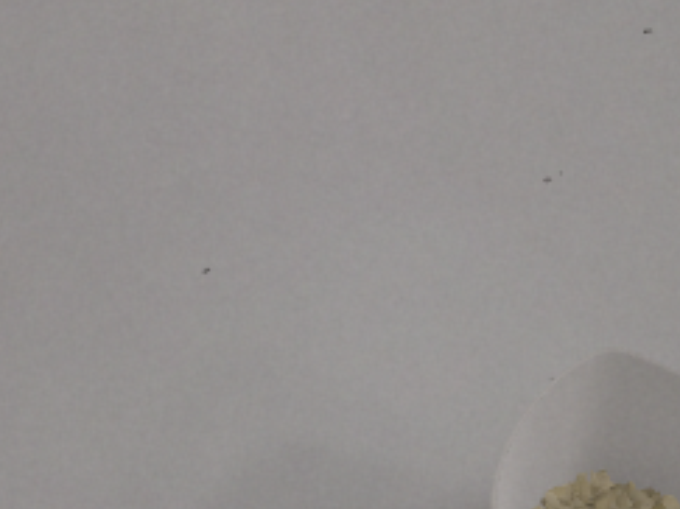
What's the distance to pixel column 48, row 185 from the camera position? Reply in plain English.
About 0.402 m from the camera.

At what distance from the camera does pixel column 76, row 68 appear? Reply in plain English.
It's about 0.421 m away.

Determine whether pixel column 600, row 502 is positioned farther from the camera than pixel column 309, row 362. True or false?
false

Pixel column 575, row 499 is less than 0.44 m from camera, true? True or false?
true

